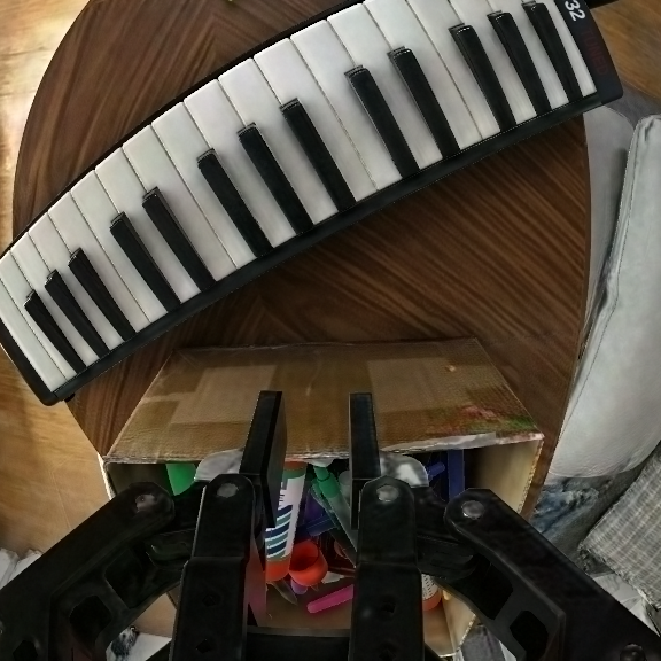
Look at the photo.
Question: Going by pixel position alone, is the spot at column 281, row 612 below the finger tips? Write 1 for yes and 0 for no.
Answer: 1

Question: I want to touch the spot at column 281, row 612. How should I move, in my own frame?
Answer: Left: 41 millimetres; down: 263 millimetres; forward: 54 millimetres

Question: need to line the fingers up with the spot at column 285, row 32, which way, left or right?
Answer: Left

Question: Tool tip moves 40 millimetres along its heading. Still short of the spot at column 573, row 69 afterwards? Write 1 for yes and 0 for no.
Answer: 1

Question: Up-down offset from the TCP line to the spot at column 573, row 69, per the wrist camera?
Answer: Up: 132 millimetres

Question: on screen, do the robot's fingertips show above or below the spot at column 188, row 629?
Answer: Above

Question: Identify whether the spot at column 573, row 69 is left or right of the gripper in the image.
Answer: Right

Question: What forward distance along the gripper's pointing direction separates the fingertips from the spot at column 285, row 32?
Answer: Approx. 97 millimetres

